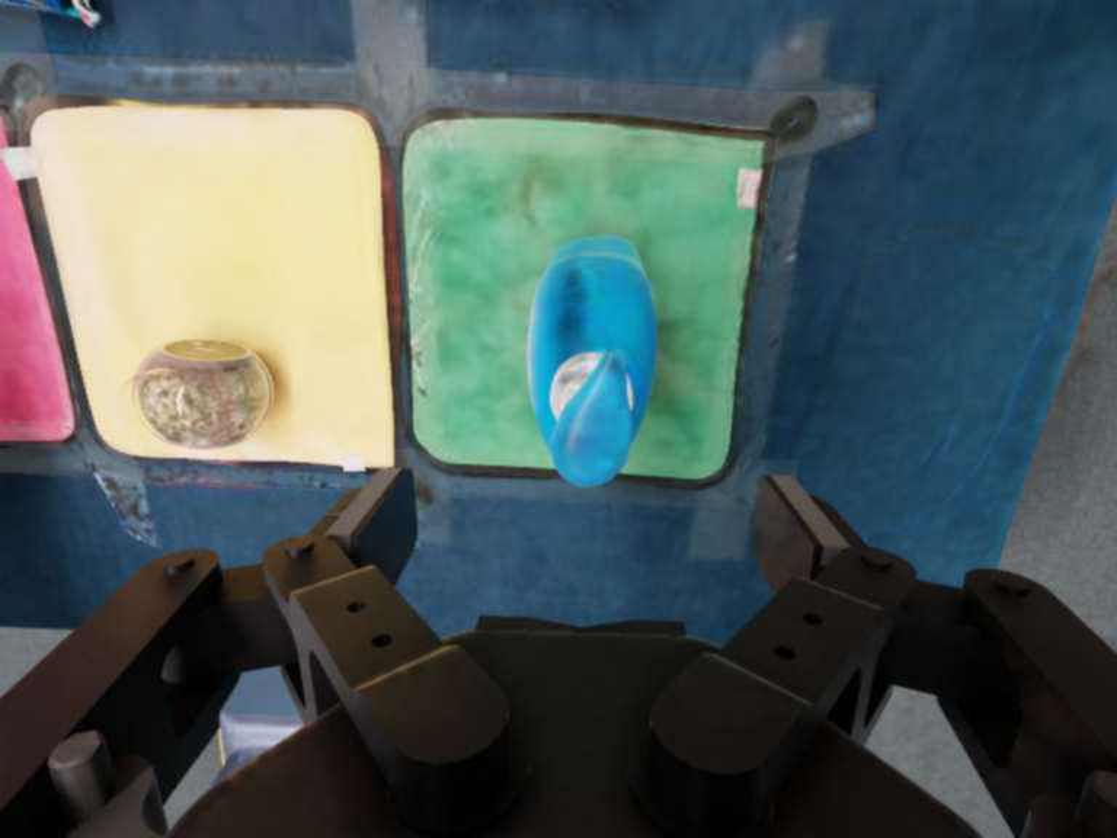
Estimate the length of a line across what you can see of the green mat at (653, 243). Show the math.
Physical span: about 28.7 cm
Edges: (433, 217), (796, 260)
Apparent span = sqrt((796 - 433)^2 + (260 - 217)^2) = 366 px
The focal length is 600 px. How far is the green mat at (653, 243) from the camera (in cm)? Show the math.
Depth = focal length * physical span / apparent span = 600 * 28.7 / 366 = 47.0 cm
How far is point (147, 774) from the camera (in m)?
0.071
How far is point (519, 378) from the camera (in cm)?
50.5
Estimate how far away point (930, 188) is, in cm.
44.9
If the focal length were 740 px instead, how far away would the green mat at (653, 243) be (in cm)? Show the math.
Depth = focal length * physical span / apparent span = 740 * 28.7 / 366 = 58.0 cm
